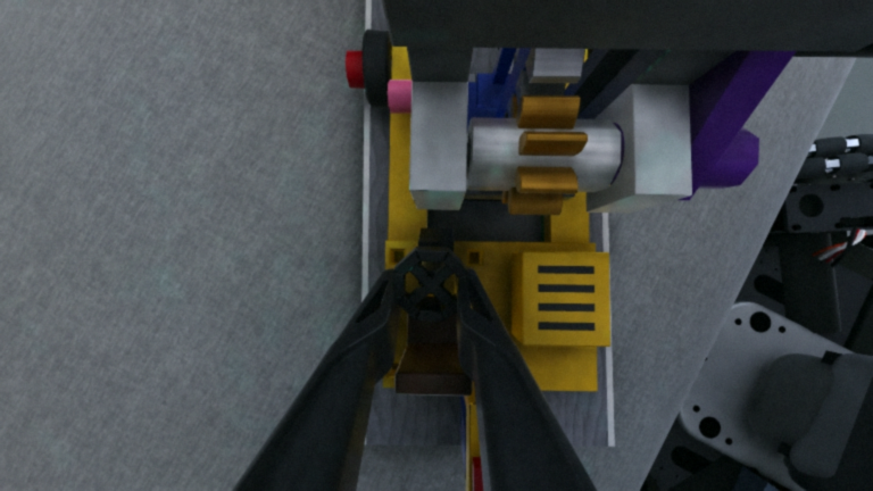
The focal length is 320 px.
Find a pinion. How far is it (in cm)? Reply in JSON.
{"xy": [533, 168], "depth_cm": 5.7}
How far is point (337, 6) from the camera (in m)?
0.164
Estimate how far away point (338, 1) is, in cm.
16.4
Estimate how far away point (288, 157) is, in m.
0.161
